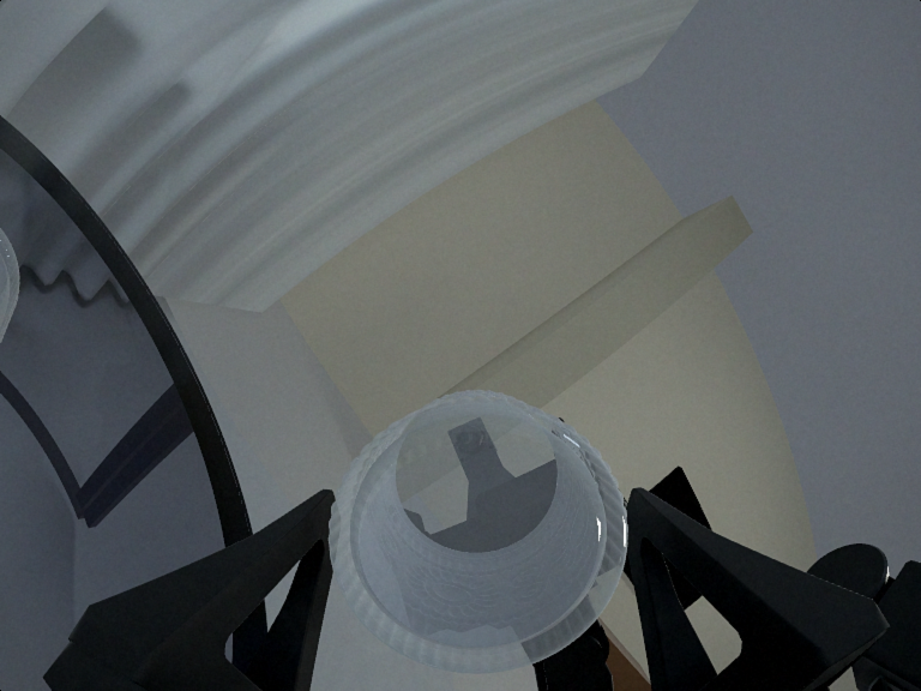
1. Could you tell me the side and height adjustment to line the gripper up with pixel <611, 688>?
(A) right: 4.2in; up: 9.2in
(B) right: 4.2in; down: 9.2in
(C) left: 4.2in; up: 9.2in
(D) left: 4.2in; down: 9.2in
(B)
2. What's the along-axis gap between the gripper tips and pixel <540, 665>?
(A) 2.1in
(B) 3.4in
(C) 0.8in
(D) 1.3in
(D)
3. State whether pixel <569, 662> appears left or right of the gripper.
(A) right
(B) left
(A)
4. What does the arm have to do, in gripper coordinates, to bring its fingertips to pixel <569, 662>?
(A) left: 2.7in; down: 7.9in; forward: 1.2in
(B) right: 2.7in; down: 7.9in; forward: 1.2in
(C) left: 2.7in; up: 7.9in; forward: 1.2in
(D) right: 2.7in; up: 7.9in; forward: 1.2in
(B)
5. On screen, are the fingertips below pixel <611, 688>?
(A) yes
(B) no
(B)
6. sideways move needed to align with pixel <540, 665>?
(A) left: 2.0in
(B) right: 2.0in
(B)
